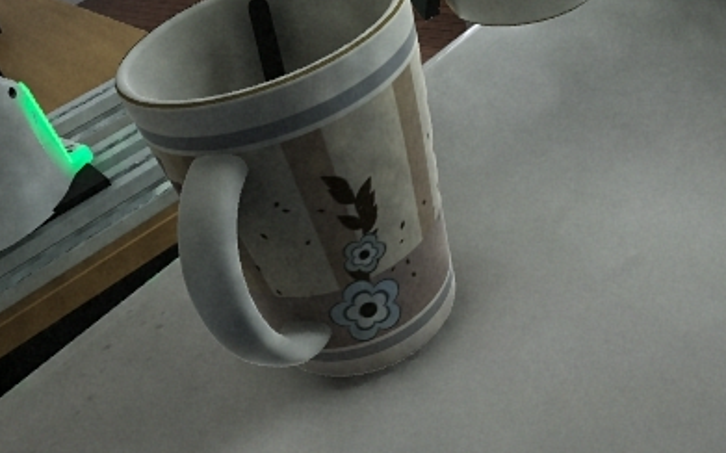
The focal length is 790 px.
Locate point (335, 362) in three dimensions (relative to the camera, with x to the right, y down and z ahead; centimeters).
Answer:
(-0.9, 4.4, 26.0)

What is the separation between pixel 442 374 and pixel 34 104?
47.5 centimetres

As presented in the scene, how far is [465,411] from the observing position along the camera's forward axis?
24.3 centimetres

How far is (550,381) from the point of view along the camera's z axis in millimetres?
244

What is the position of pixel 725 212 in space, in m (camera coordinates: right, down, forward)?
(0.126, -0.005, 0.281)

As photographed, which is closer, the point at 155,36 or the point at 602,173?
the point at 155,36

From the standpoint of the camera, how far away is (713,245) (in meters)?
0.27

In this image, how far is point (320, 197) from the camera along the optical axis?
21.4 centimetres

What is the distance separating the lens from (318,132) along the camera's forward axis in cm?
20.2

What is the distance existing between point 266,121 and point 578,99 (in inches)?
8.33

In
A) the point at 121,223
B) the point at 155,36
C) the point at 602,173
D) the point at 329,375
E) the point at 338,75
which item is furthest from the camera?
the point at 121,223

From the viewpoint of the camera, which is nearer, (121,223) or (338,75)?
(338,75)

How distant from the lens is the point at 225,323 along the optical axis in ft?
0.68

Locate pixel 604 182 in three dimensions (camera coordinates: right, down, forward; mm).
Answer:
(94, -17, 313)

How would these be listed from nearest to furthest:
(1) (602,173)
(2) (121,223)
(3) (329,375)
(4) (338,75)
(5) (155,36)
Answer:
(4) (338,75) → (5) (155,36) → (3) (329,375) → (1) (602,173) → (2) (121,223)

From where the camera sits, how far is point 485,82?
0.40m

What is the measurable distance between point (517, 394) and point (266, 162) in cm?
10.6

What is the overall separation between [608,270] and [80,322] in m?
0.47

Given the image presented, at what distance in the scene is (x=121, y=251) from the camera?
2.048 ft

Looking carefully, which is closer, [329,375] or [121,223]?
[329,375]

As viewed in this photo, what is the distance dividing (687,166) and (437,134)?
11.4 cm

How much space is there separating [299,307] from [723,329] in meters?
0.13

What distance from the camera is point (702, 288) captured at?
256 mm
